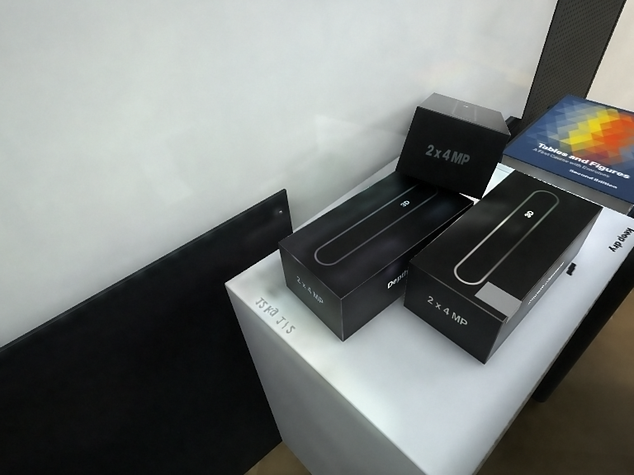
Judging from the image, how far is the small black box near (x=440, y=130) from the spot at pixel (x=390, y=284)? 17 cm
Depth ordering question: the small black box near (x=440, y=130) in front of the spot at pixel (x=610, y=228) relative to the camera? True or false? True
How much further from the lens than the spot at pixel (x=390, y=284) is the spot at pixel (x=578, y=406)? 47 cm
